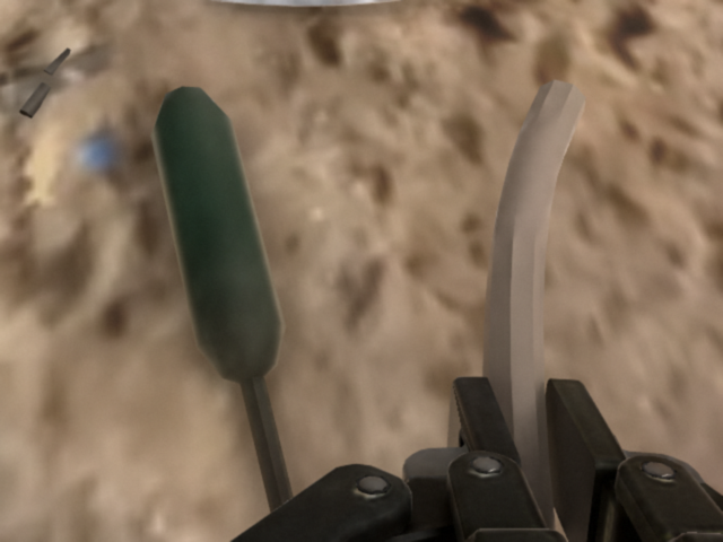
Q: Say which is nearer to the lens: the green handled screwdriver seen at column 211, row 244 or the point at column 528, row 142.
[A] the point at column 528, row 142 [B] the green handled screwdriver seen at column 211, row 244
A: A
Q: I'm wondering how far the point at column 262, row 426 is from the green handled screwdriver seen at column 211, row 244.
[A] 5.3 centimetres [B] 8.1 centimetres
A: A
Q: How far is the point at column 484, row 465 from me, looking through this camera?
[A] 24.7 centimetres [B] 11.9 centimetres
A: B
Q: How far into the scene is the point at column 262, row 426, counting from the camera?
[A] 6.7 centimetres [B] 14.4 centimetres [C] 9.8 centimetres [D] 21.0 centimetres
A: D
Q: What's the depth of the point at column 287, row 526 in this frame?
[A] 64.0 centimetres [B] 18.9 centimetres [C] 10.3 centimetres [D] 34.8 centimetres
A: C
